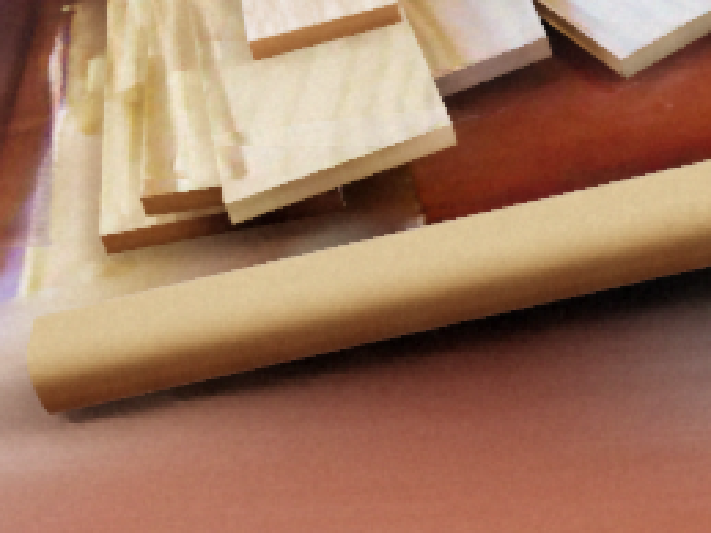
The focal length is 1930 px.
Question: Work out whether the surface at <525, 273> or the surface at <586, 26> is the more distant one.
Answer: surface at <586, 26>

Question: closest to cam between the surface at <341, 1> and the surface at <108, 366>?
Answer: surface at <108, 366>

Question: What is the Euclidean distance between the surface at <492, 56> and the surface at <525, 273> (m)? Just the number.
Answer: 0.11

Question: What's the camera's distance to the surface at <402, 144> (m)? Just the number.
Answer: 0.52

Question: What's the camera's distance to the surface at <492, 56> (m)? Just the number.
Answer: 0.55

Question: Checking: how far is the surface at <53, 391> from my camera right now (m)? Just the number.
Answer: 0.49

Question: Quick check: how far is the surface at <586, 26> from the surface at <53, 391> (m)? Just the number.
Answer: 0.19

